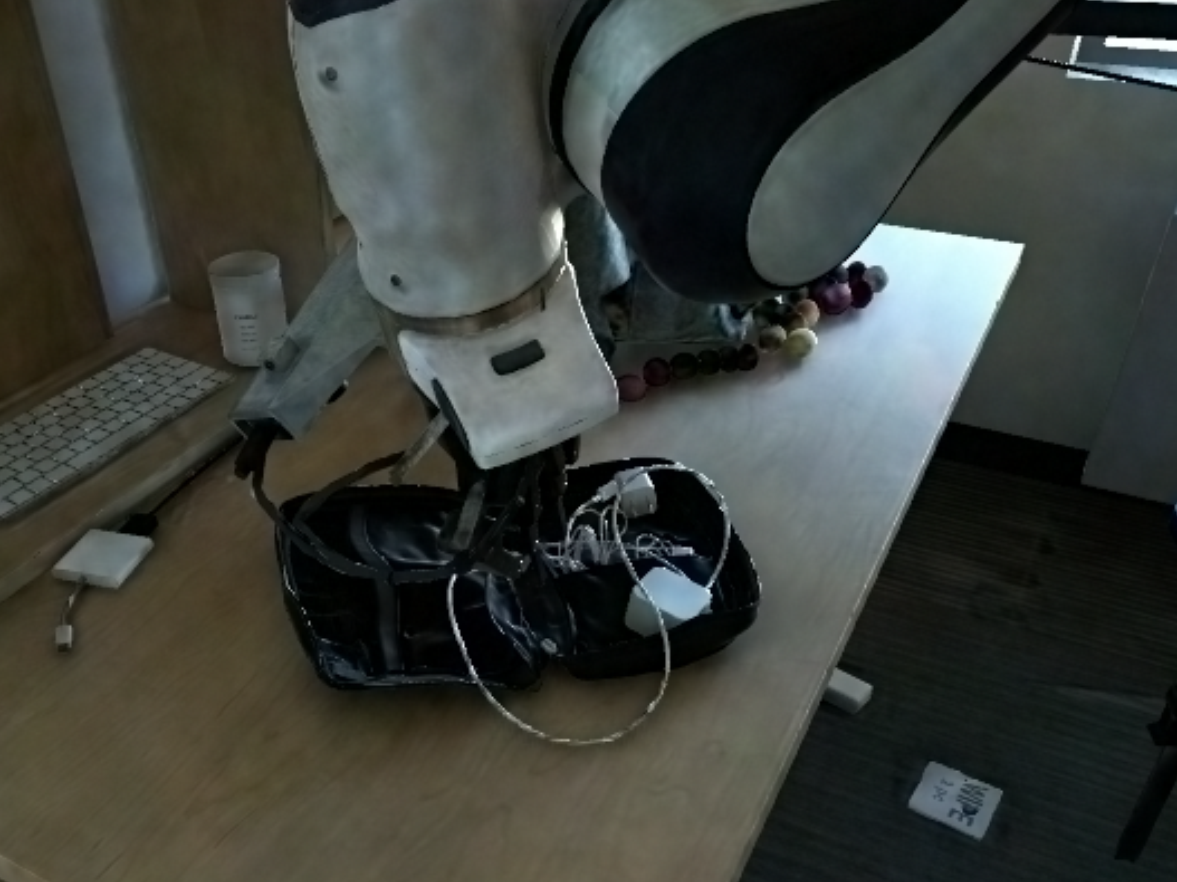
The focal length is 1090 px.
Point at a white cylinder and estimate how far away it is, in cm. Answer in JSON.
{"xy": [255, 275], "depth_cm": 100.9}
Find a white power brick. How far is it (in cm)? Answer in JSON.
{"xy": [682, 597], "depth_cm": 73.0}
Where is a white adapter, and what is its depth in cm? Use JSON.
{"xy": [97, 545], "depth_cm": 84.3}
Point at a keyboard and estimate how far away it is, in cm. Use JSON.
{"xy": [146, 380], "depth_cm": 103.1}
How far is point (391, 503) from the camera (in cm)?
86.1
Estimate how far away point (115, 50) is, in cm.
109.9
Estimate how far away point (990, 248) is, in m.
1.301
